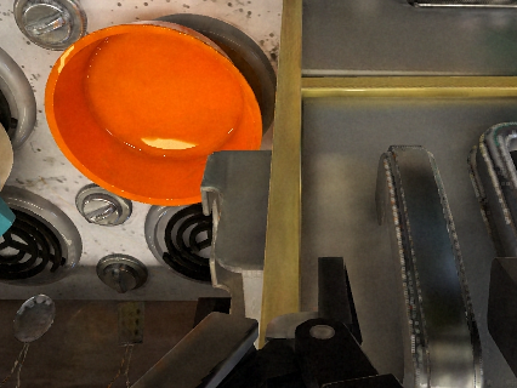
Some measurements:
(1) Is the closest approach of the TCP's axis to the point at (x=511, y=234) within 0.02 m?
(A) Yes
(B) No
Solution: B
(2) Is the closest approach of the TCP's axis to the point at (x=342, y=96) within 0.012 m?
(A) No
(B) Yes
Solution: A
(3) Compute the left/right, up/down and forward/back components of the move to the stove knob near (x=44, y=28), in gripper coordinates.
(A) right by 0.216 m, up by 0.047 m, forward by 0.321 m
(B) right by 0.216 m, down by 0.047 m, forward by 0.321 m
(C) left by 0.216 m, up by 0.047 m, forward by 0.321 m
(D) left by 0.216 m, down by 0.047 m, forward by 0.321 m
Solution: C
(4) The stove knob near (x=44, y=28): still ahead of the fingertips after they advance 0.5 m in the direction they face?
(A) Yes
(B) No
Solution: B
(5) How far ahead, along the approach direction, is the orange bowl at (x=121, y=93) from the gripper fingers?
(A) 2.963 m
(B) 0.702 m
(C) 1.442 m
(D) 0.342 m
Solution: D
